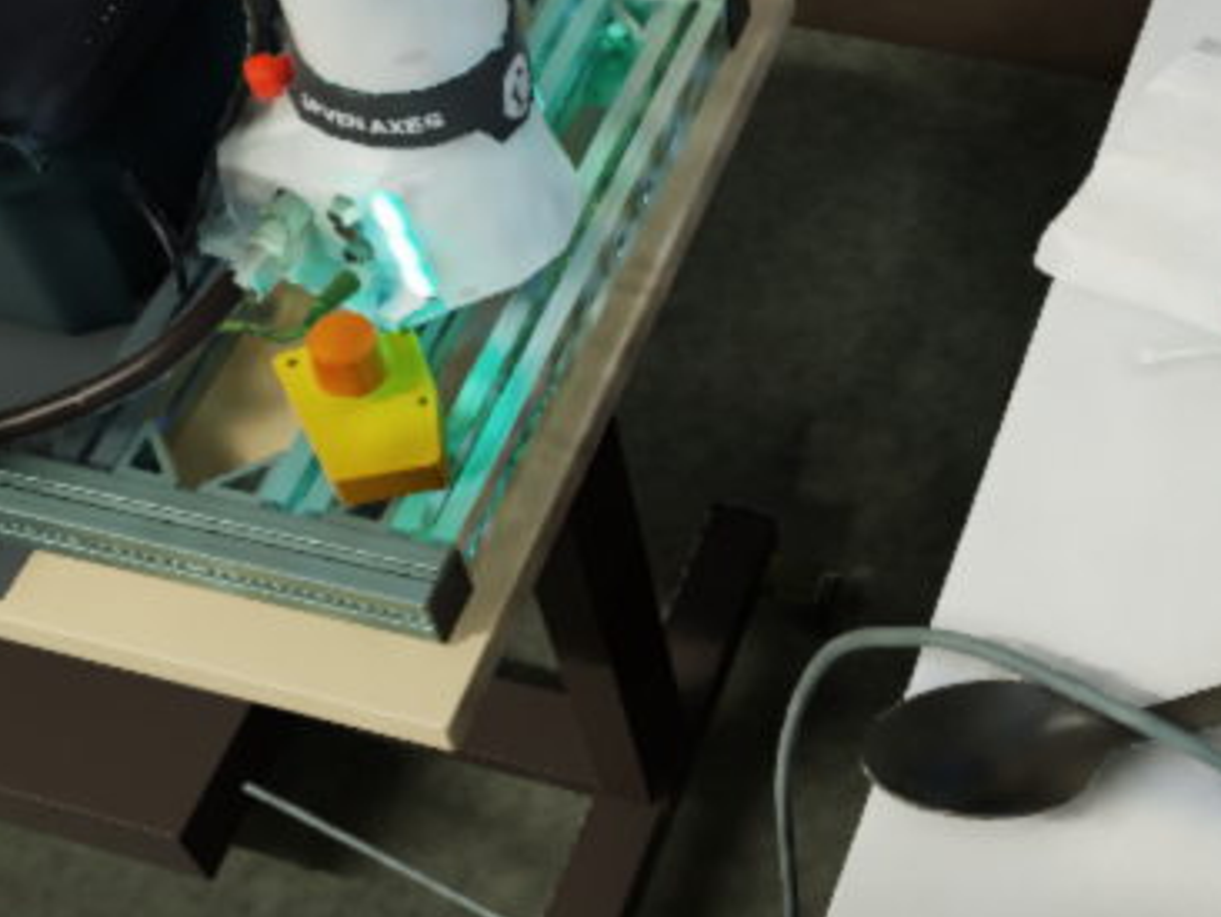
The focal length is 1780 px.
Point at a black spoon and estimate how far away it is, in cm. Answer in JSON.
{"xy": [932, 731], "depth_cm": 74.7}
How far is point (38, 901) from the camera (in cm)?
170.1
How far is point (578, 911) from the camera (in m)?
1.53
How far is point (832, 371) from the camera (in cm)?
200.8
